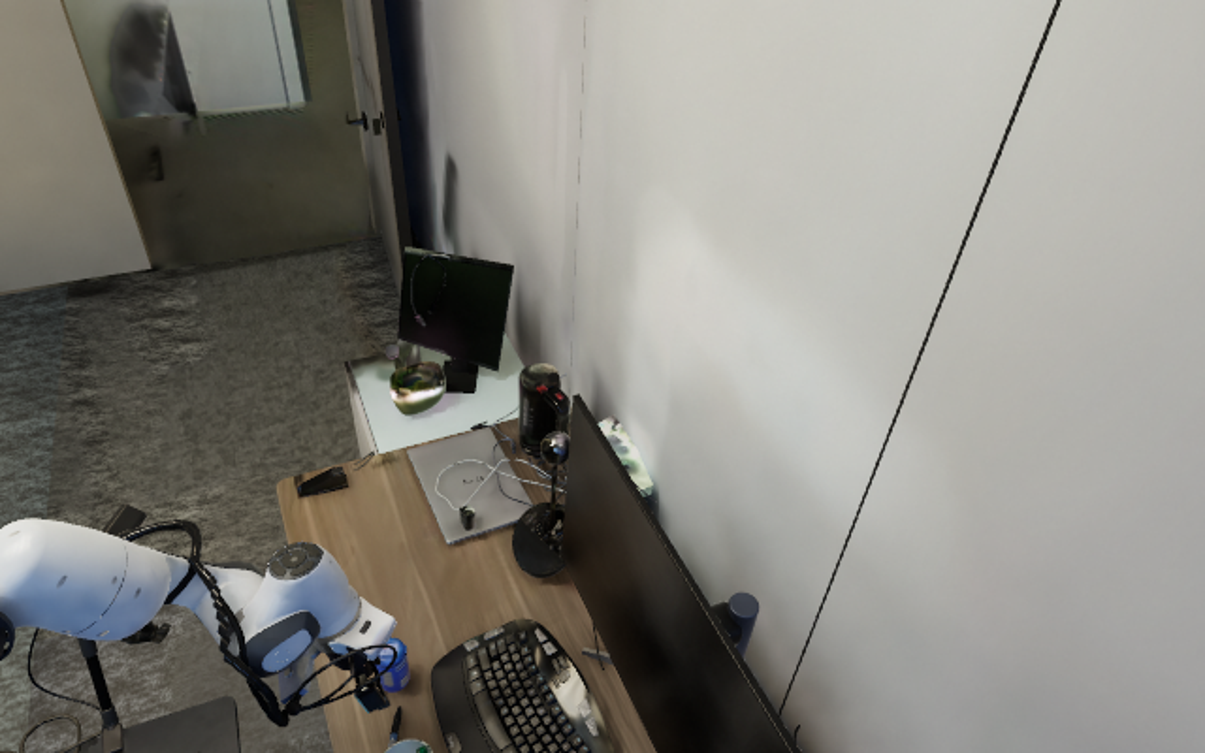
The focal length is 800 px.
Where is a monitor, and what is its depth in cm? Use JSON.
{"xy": [467, 313], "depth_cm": 230.3}
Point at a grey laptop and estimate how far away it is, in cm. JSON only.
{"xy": [458, 482], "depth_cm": 183.8}
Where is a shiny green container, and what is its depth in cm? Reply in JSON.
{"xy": [407, 386], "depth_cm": 224.9}
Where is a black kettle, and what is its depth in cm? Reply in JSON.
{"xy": [539, 394], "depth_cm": 184.1}
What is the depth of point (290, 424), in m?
3.04
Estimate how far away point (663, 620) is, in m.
1.16
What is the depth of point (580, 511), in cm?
142.5
